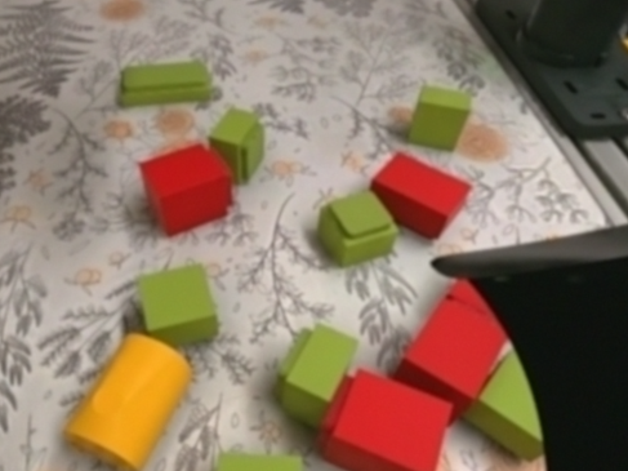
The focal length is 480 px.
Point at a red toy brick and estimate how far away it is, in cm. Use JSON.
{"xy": [366, 425], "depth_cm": 18.0}
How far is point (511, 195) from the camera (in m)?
0.298
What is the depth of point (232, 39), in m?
0.401
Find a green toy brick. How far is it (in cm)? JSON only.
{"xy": [363, 221], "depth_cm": 25.0}
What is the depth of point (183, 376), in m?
0.206
